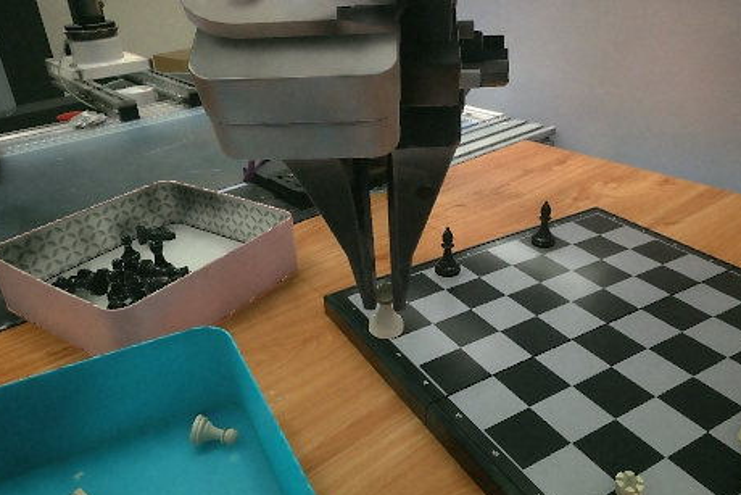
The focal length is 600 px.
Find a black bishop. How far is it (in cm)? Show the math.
Position in the image: (545, 237)
Opposite edges: (543, 205), (543, 247)
Apparent span = 247 - 205 = 42 px
Real span: about 3.5 cm
Depth = focal length * real span / apparent span = 600 * 3.5 / 42 = 50.0 cm
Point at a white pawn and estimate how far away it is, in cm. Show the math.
Position in the image: (379, 328)
Opposite edges: (385, 283), (385, 338)
Apparent span = 338 - 283 = 55 px
Real span: about 2.6 cm
Depth = focal length * real span / apparent span = 600 * 2.6 / 55 = 28.4 cm
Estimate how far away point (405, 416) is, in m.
0.353
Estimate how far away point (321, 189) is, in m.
0.211
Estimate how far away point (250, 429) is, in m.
0.345
